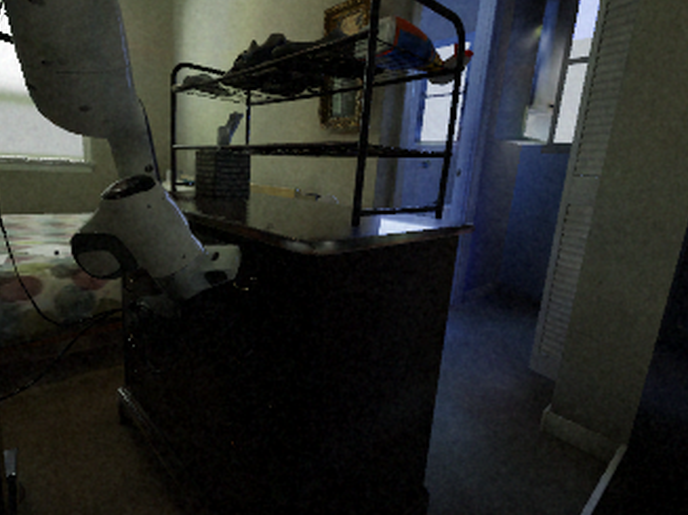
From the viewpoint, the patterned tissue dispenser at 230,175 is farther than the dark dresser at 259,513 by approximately 10 inches.
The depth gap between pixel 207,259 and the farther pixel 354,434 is 8 inches.
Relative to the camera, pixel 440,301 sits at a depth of 35 inches.
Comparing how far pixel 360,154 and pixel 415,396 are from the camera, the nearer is pixel 360,154.
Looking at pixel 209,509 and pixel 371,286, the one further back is pixel 209,509.
